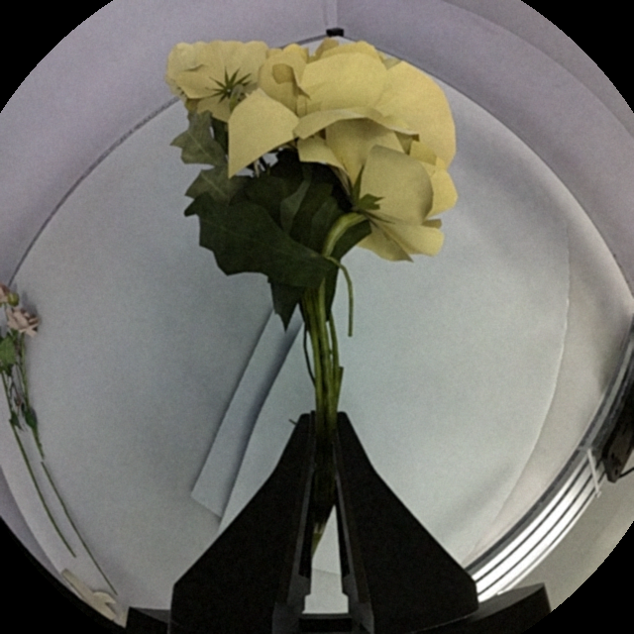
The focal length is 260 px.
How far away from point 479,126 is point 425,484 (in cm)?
41.1

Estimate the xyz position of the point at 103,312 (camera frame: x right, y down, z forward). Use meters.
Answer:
(-0.222, -0.005, 0.206)

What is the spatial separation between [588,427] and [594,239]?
244 mm

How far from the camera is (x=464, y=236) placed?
7.72 inches

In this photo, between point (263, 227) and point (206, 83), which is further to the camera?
point (206, 83)

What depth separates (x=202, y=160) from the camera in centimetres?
10.7

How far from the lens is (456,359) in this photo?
0.178m

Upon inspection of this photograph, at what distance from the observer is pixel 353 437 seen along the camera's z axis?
7.4 cm

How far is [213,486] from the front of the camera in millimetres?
170

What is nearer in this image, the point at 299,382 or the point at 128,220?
the point at 299,382

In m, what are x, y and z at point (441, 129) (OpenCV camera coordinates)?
(0.048, -0.073, 0.074)

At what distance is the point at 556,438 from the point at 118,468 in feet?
1.438

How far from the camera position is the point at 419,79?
0.061 metres

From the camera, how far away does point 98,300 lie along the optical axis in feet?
0.687

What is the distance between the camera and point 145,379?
19.1 cm

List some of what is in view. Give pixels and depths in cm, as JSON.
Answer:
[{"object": "pale pink flowers", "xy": [29, 322], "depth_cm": 19.5}, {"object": "yellow flowers", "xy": [300, 97], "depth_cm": 5.5}]

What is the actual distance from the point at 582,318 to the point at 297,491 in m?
0.325
